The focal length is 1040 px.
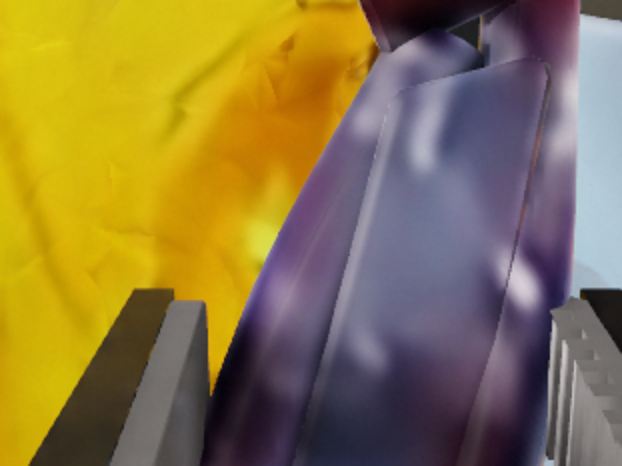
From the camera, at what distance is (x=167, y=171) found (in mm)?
294

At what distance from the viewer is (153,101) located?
30.3 centimetres

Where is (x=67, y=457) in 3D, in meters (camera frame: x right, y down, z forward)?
(-0.015, 0.014, 0.065)

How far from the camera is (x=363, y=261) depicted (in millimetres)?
88

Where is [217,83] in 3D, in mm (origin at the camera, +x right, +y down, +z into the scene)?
(-28, -44, 308)

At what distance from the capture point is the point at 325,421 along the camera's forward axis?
8.8cm

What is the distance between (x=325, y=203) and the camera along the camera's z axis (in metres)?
0.089

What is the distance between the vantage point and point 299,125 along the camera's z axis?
0.317 metres

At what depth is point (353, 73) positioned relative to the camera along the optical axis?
0.334 metres

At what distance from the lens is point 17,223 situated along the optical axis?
27.7 cm

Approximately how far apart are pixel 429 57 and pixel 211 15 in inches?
8.98

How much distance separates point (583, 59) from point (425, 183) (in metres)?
0.269

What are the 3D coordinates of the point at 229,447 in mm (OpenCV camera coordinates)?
(-7, 18, 87)

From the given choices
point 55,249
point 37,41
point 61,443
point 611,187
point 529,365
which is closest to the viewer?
point 61,443

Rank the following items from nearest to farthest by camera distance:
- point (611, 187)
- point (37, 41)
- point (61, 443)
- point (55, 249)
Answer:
point (61, 443) < point (55, 249) < point (37, 41) < point (611, 187)

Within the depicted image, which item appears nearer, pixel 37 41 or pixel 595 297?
pixel 595 297

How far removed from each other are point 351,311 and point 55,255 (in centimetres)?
19.8

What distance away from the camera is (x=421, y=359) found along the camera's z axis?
8.7cm

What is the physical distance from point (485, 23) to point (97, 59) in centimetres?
22.9

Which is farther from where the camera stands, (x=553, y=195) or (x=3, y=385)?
(x=3, y=385)

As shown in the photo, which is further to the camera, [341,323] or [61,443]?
[341,323]

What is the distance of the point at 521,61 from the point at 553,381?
2.7 cm
